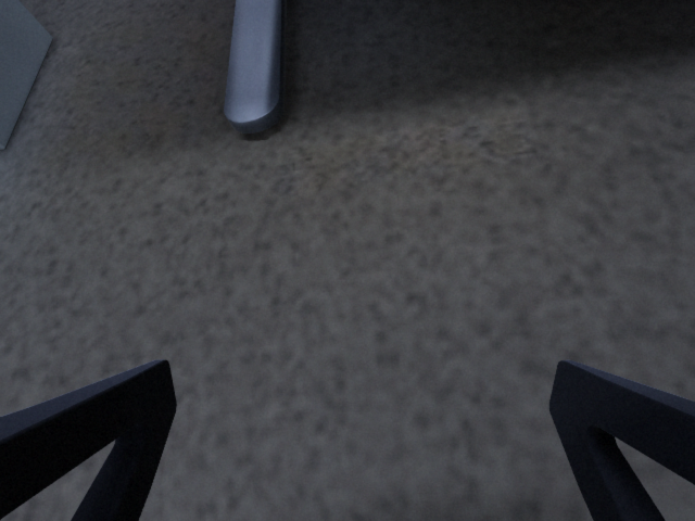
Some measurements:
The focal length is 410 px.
Estimate the camera's range to the spot at (278, 371). Measure in inches. Format: JSON
Answer:
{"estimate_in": 14.8}
Compute the norm of the vector from the spot at (692, 269) to the spot at (279, 246). Measure in inches. Format: JSON
Answer:
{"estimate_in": 14.6}
What is the distance between the camera and the spot at (154, 26)? Measure in inches. Format: JSON
Answer:
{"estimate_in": 26.8}
